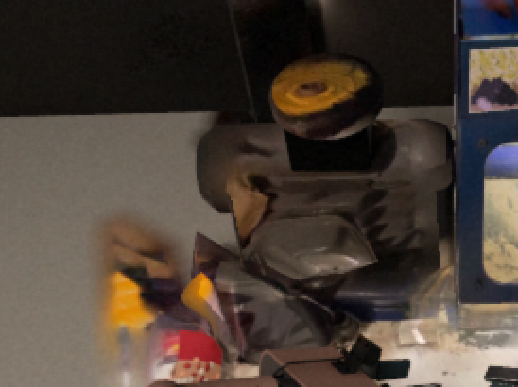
**Question:** Edge to edge, how wide is the buffing wheel at (312, 100)? Tell me briefly.
**Answer:** 136 mm wide.

**Question:** The buffing wheel at (312, 100) is how far from the camera? Tell me briefly.
**Answer:** 1067 mm from the camera.

